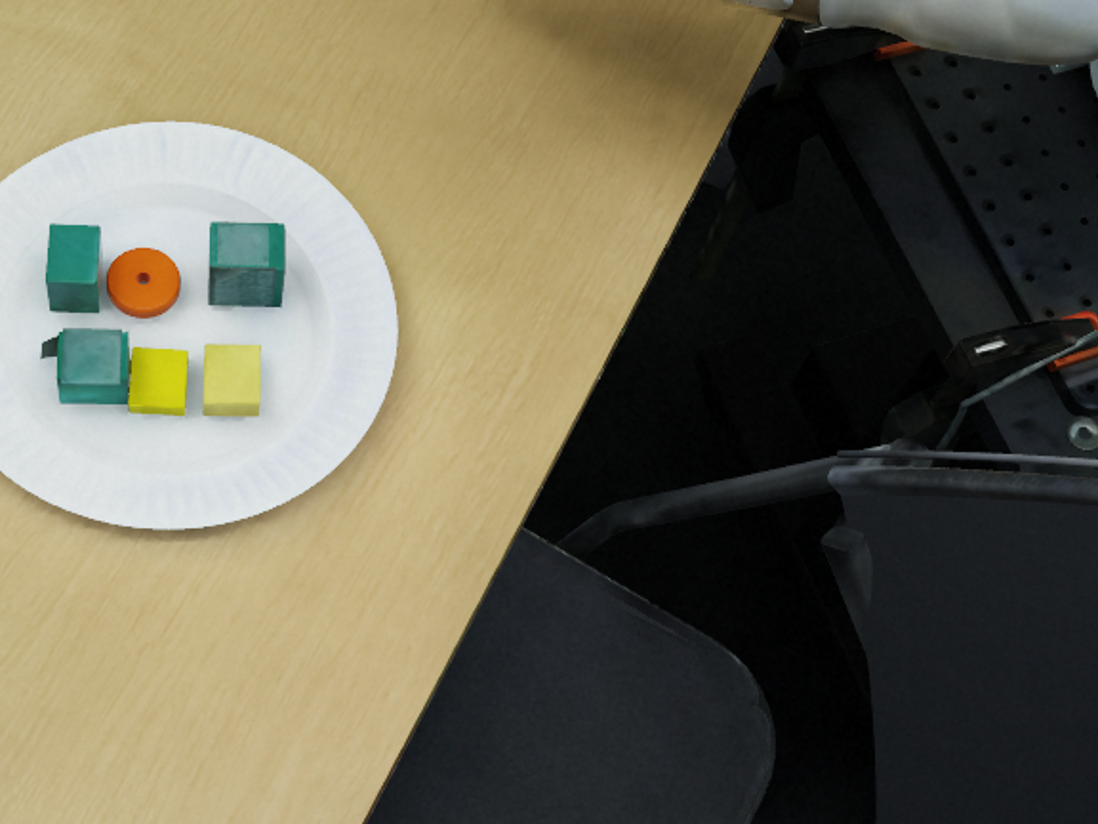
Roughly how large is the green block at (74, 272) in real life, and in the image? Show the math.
Real size: about 4.4 cm
Endpoints: (74, 225), (74, 312)
Apparent size = 312 - 225 = 87 px
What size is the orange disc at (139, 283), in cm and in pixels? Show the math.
Real size: about 3.6 cm
Endpoints: (107, 283), (180, 283)
Apparent size = 180 - 107 = 73 px
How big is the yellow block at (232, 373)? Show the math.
Real size: about 3.6 cm
Endpoints: (231, 415), (233, 343)
Apparent size = sqrt((233 - 231)^2 + (415 - 343)^2) = 72 px
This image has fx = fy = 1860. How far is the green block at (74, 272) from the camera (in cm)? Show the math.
Depth = focal length * real size / apparent size = 1860 * 4.4 / 87 = 94.1 cm
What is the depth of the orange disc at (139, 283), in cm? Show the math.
Depth = focal length * real size / apparent size = 1860 * 3.6 / 73 = 91.7 cm
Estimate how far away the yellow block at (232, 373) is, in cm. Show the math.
Depth = focal length * real size / apparent size = 1860 * 3.6 / 72 = 93.0 cm
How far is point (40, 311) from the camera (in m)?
0.926
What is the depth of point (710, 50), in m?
1.037
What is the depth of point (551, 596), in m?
1.116
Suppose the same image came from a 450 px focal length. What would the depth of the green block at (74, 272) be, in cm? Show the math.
Depth = focal length * real size / apparent size = 450 * 4.4 / 87 = 22.8 cm
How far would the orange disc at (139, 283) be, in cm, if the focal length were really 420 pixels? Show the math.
Depth = focal length * real size / apparent size = 420 * 3.6 / 73 = 20.7 cm
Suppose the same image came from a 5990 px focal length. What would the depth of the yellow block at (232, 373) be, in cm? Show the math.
Depth = focal length * real size / apparent size = 5990 * 3.6 / 72 = 299.5 cm
